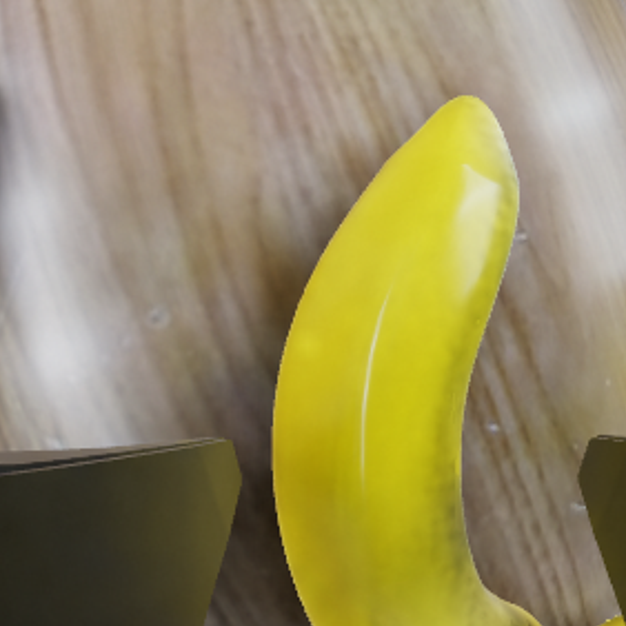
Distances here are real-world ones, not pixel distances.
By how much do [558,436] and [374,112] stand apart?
10.3 centimetres

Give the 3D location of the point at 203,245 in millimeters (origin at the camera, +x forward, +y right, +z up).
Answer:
(129, -25, 15)

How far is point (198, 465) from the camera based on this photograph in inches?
3.26

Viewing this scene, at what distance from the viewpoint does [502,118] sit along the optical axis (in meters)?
0.148

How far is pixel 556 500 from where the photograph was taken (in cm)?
14.8

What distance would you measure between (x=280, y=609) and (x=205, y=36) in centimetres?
14.4

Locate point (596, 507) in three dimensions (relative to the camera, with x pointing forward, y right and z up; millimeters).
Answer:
(87, 49, -34)

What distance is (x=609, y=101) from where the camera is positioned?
0.516 feet

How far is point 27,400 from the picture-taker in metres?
0.119

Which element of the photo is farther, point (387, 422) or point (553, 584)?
point (553, 584)

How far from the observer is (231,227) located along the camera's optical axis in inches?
5.14

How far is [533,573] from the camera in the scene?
14.6 centimetres

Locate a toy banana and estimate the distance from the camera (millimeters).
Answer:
(380, 318), 102 millimeters

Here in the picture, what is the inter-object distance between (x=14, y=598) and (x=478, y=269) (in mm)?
95

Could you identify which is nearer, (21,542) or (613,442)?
(21,542)

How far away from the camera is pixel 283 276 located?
13.3 centimetres

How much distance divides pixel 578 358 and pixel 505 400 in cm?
2.8
